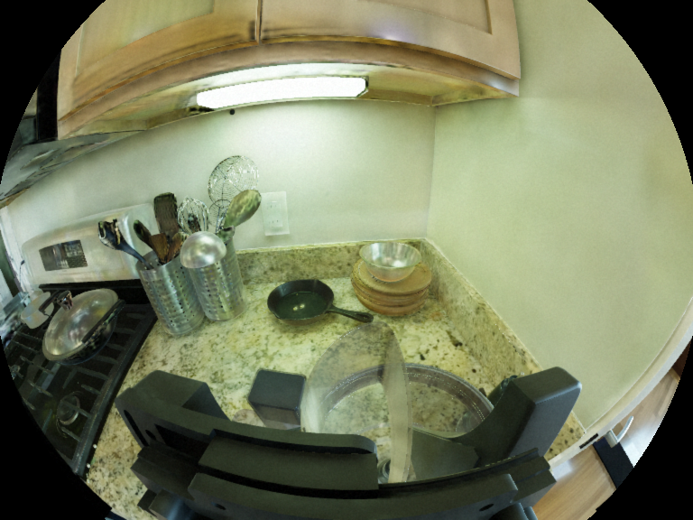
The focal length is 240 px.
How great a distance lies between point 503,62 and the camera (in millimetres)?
212

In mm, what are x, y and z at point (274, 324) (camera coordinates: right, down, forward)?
(-161, 145, 520)

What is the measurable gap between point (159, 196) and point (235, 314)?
324 millimetres

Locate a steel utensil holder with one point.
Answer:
[224,308]

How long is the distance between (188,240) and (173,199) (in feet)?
0.50

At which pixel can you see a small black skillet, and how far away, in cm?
[304,297], 60.4 cm

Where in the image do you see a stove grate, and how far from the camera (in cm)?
(106,394), 25.6 cm

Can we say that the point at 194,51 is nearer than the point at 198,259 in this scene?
Yes

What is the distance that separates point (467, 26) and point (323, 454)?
0.41 m

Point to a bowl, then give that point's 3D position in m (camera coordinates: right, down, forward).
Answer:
[397,260], at (0.125, 0.001, 0.592)

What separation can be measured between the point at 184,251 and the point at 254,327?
245 millimetres

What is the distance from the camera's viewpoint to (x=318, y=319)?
1.705 feet

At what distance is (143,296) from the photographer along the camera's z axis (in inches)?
20.25

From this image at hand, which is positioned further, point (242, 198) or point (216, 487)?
point (242, 198)

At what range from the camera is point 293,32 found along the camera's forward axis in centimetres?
18.1

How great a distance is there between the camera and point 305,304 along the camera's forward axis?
1.897 feet

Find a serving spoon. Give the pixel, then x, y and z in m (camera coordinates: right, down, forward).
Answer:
(247, 199), at (-0.193, -0.117, 0.441)

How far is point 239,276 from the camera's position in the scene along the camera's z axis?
529 mm

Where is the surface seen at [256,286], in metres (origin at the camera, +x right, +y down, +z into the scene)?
(-0.252, 0.075, 0.652)

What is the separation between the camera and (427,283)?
52.2 cm

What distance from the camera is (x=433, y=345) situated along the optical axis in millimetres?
460

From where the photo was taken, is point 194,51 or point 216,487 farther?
point 194,51
